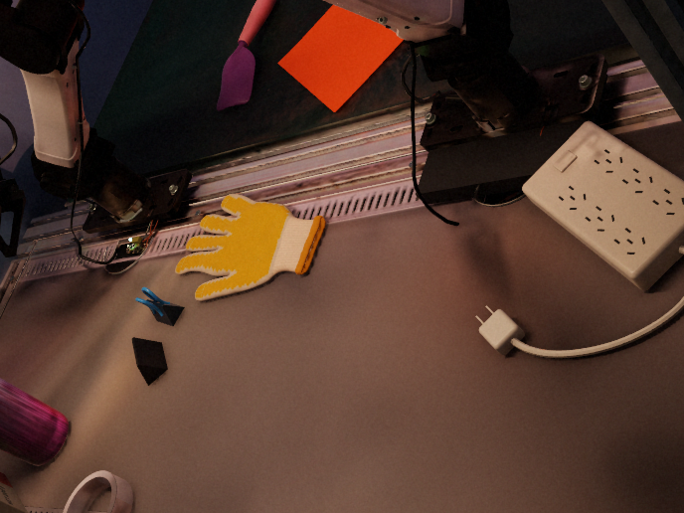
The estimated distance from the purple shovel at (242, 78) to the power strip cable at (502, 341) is 70 cm.
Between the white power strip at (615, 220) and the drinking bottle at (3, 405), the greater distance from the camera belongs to the drinking bottle.
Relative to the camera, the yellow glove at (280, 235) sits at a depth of 118 cm.
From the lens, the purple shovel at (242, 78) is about 144 cm away.
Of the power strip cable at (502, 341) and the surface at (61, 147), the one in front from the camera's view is the power strip cable at (502, 341).
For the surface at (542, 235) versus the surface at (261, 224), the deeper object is the surface at (261, 224).
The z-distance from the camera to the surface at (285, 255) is 116 cm.
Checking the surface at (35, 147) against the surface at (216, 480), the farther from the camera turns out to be the surface at (35, 147).
